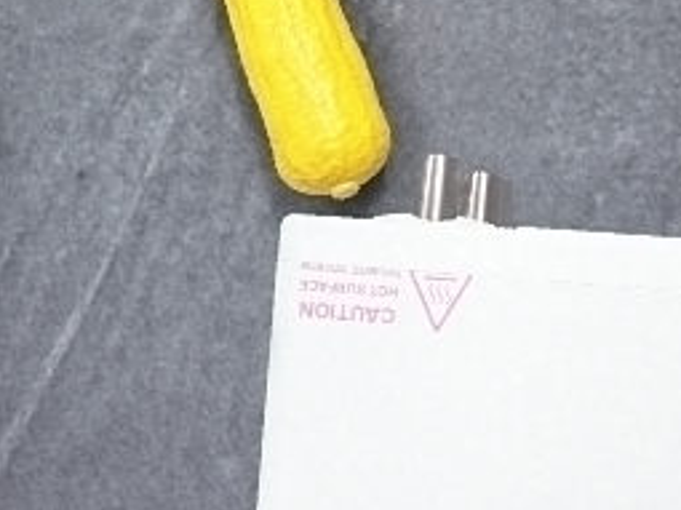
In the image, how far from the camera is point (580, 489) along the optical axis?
579mm

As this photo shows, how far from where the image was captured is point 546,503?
58.2 cm

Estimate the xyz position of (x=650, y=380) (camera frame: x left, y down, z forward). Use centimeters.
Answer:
(-8.0, 3.3, 57.6)

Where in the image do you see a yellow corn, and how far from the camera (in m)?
(345, 142), 0.768 m

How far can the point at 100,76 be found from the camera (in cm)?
83.4

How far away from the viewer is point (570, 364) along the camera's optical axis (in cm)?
58.1

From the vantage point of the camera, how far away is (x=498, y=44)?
79.5 cm

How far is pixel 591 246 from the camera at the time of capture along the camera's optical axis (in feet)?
1.905

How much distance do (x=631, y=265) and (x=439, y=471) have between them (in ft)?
0.245

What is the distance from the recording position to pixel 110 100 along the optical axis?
2.731 feet

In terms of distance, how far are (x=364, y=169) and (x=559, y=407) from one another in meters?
0.213

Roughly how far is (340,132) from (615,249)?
206 mm

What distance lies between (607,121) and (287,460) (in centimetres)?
23.7

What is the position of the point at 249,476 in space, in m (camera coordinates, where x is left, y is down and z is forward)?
(0.033, 0.081, 0.813)

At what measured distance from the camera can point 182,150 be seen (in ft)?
2.705
